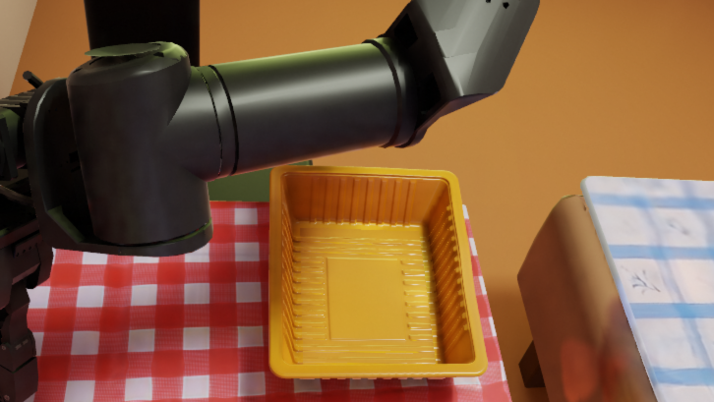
Along the camera's viewing axis, the orange plastic tray near 337,280 is 85.7 cm out.
Along the camera's viewing axis, pixel 464,280 is 80.2 cm out.
Along the camera's viewing axis, pixel 535,6 is 57.7 cm out.
Along the camera's viewing axis, pixel 175,254 is 51.5 cm out.
Along the camera's viewing axis, pixel 98,239 is 52.4 cm out.
Along the camera's viewing axis, pixel 244,184 is 147.6 cm out.
From pixel 535,6 to the orange plastic tray near 337,280 it is 38.8 cm.
